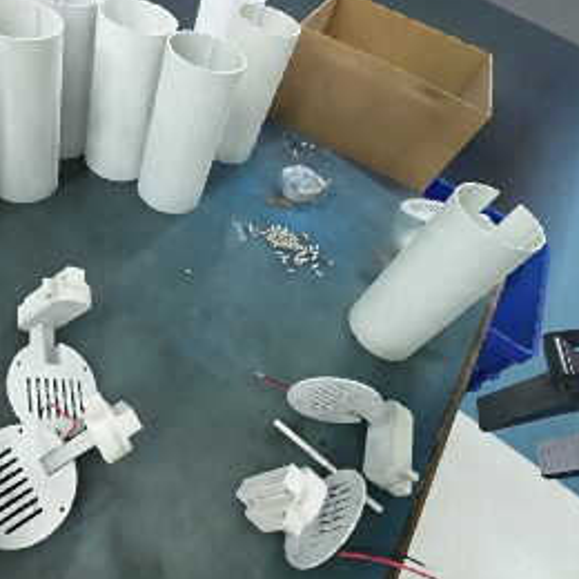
> Can you tell me which is farther away, the point at (108, 370) or the point at (326, 168)?
the point at (326, 168)
> Estimate the true distance between the point at (21, 473) and the point at (108, 370).
4.6 in
> how far away is the point at (21, 473) from the camera in this shot
12.3 in
